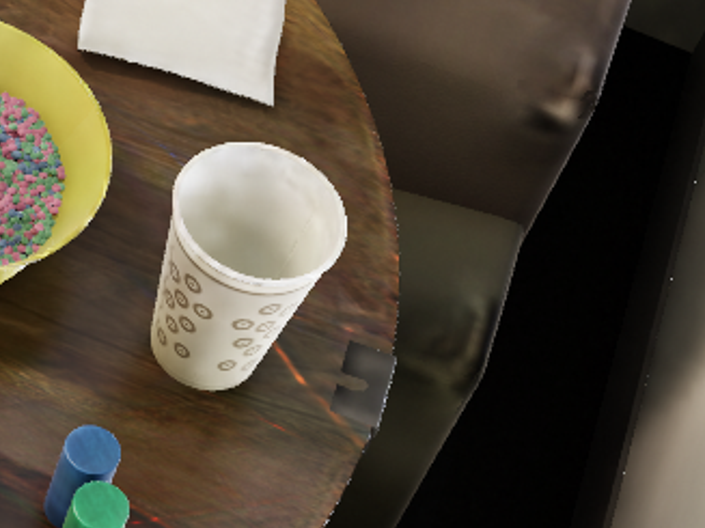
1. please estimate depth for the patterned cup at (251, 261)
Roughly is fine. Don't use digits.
four feet
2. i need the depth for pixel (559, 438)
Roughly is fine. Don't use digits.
nine feet
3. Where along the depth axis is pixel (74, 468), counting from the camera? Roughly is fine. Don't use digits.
four feet
